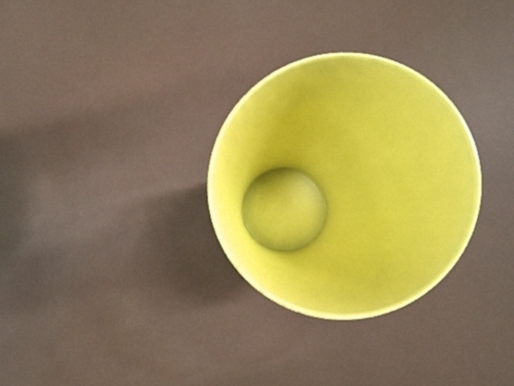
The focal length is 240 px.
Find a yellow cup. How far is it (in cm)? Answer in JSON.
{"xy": [325, 225], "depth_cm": 14.6}
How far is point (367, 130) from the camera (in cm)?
9.3
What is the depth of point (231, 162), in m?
0.090
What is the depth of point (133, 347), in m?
0.157
